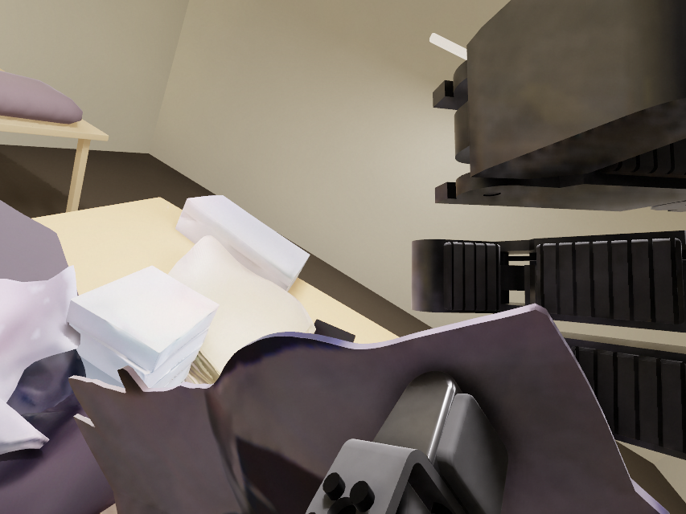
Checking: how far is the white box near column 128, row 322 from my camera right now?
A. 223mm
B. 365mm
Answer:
B. 365mm
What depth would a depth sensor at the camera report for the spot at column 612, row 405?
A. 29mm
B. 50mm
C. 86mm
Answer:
C. 86mm
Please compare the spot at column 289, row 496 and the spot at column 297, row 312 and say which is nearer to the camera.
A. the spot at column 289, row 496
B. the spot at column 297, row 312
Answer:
A. the spot at column 289, row 496
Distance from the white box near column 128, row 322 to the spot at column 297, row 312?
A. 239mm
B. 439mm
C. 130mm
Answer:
B. 439mm
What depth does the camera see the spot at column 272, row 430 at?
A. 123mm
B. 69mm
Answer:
A. 123mm
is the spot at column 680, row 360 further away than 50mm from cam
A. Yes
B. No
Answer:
A. Yes
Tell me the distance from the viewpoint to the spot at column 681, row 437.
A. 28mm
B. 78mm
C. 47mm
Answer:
B. 78mm
